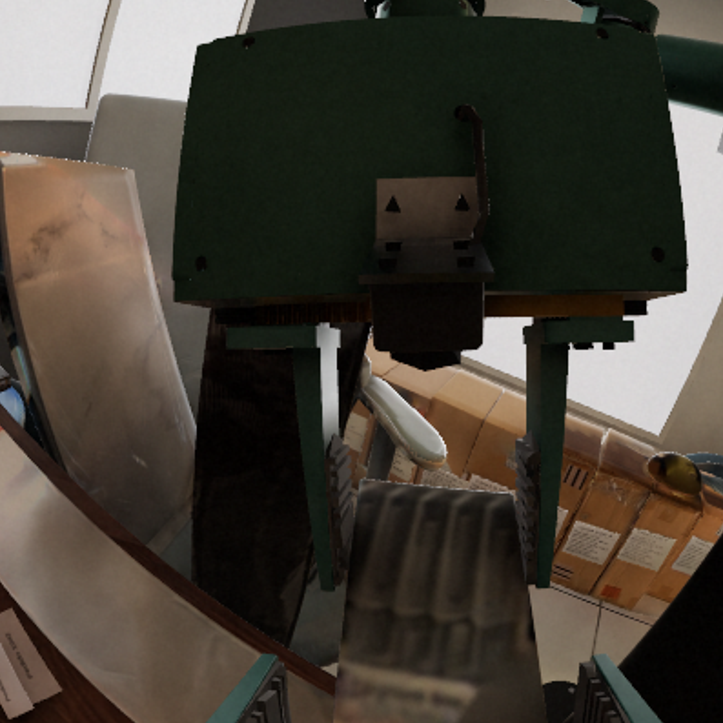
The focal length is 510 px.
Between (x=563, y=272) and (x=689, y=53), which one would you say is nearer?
(x=563, y=272)

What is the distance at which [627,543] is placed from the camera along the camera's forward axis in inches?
54.27

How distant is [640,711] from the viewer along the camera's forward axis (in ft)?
0.24

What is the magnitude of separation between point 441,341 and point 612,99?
0.304 ft

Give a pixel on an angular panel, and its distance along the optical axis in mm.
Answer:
[81, 264], 652 mm

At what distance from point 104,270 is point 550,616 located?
1.53 meters

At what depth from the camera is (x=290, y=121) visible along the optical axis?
0.14 meters

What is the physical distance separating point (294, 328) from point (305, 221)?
0.03 metres

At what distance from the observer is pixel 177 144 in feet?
2.96

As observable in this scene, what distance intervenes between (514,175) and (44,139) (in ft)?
5.27

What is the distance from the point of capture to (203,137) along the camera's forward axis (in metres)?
0.14

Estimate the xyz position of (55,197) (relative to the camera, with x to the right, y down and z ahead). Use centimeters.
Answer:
(-43.1, -21.9, 59.3)

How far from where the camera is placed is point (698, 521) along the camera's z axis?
49.26 inches

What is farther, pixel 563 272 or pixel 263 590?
pixel 263 590

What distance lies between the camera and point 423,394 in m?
1.60

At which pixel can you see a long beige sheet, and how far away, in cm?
(183, 669), 28.3 cm

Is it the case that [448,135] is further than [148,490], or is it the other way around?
[148,490]

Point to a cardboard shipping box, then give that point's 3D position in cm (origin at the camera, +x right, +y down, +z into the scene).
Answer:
[669,523], at (93.0, 51.3, 129.9)

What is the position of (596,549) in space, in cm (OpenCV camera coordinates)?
(74.2, 61.7, 143.5)

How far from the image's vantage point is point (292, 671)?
0.30 m
